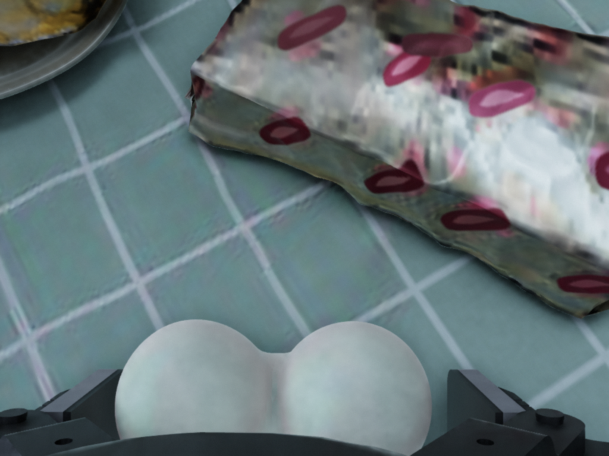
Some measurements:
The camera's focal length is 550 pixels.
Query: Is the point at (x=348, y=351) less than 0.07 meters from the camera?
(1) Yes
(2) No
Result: 2
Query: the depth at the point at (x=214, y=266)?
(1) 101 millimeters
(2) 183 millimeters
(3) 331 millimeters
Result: 2
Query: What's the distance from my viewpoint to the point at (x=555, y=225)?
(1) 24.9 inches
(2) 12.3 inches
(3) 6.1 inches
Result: 3
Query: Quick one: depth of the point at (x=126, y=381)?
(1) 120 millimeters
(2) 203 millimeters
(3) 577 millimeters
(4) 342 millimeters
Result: 1
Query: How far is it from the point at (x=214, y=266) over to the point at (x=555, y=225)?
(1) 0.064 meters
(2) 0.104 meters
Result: 2
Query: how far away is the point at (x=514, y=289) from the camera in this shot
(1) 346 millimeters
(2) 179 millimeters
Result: 2
